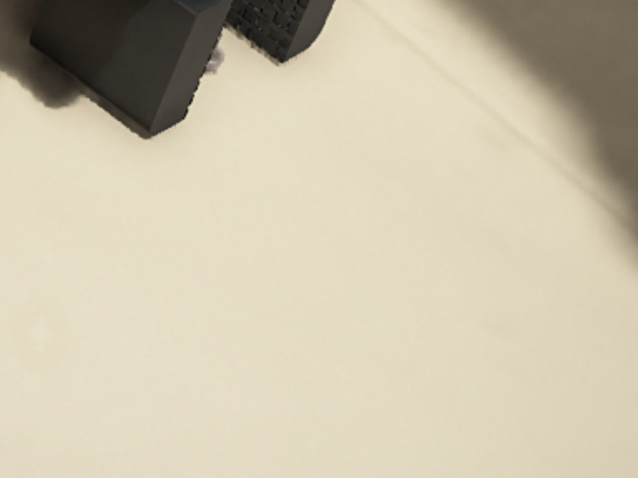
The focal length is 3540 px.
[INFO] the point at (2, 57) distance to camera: 39.2 cm.
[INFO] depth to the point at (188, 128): 39.4 cm.
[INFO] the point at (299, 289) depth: 37.9 cm.
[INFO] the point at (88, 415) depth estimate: 35.1 cm.
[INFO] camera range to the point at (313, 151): 40.0 cm.
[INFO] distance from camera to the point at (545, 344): 38.7 cm.
